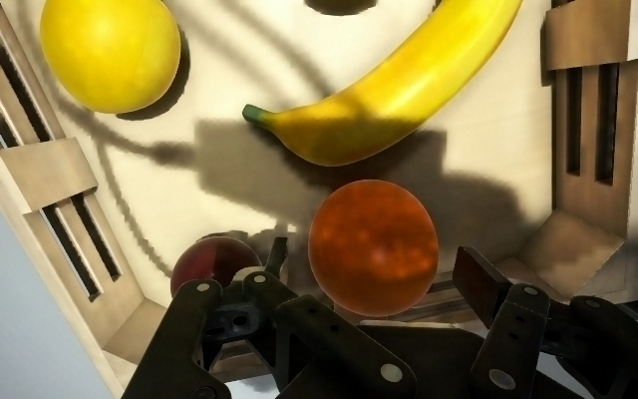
What's the orange fruit toy @ 347,241's width?
6.4 cm

Find the distance between the orange fruit toy @ 347,241 and the camera.
14.0 cm

Could you work out the distance between the orange fruit toy @ 347,241 and the yellow banana toy @ 384,121?
6.0 cm

